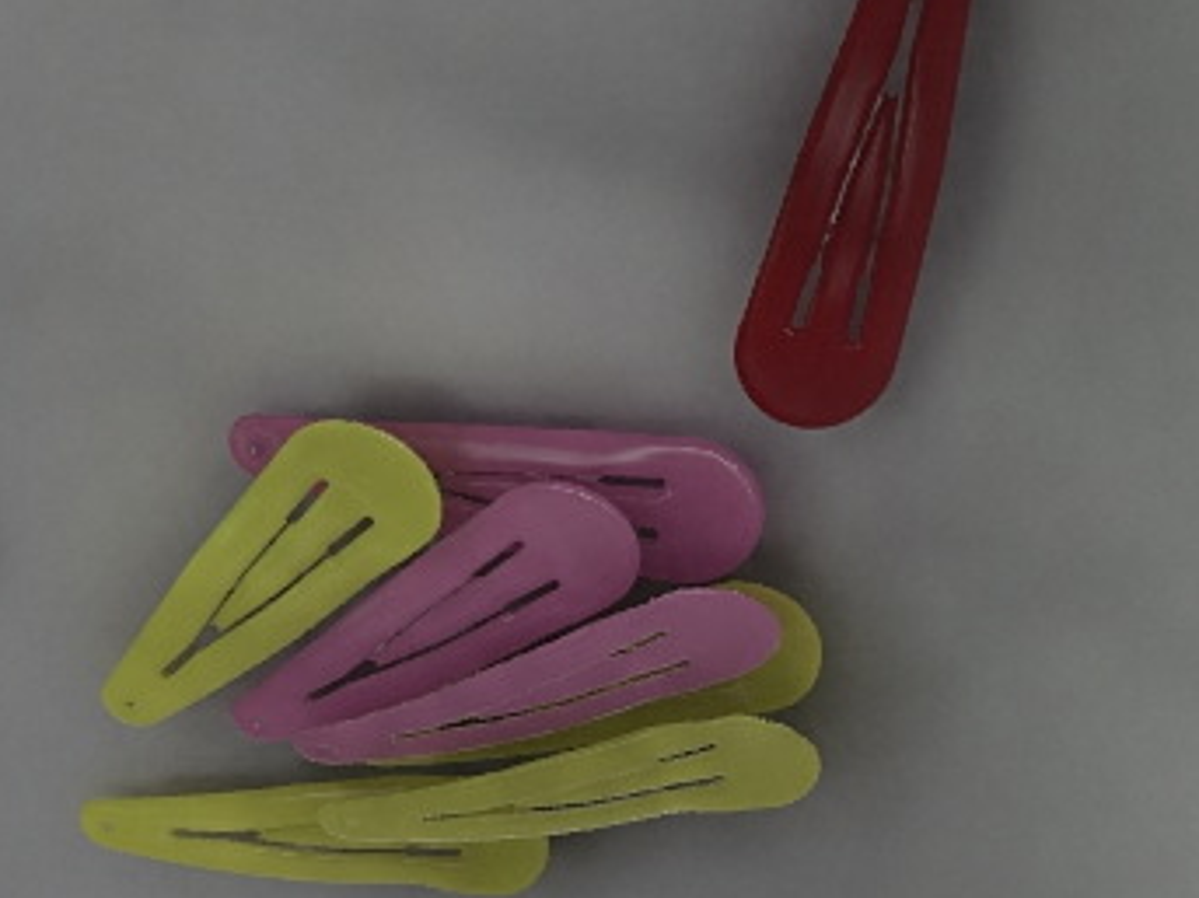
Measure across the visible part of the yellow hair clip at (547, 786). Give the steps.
Physical size ~ 4.4 cm
Edge pixels: (318, 815), (817, 753)
Size in the image = sqrt((817 - 318)**2 + (815 - 753)**2) = 503 px
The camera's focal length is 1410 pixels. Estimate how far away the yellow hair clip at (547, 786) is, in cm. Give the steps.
Distance from the camera = focal length * physical size / size in the image = 1410 * 4.4 / 503 = 12.3 cm
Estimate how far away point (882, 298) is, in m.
0.11
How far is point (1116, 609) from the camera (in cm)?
12.6
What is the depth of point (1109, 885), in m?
0.14
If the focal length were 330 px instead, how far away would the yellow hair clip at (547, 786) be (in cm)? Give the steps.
Distance from the camera = focal length * physical size / size in the image = 330 * 4.4 / 503 = 2.9 cm
